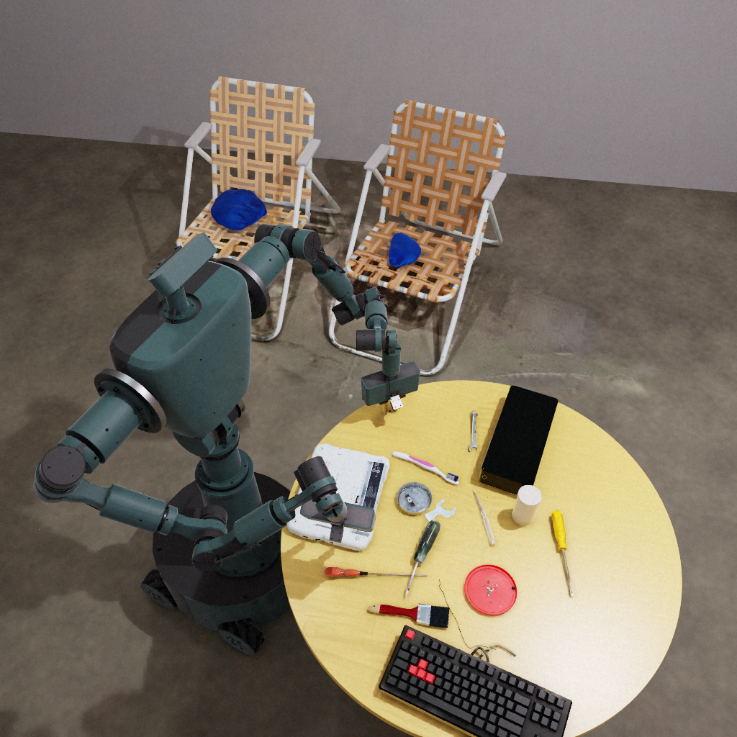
In camera coordinates, the black keyboard at <448, 694> has a depth of 1.44 meters.
In this image, the depth of the red round lid at <500, 601> is roughly 1.61 meters.
From where the picture was taken, the point at <641, 576> is about 1.65 meters away.
Along the camera's viewing axis, the green handled screwdriver at <430, 529> is 1.69 meters out.
Between the black case at <520, 406> and the point at <466, 230>, the greater distance from the camera belongs to the point at <466, 230>.
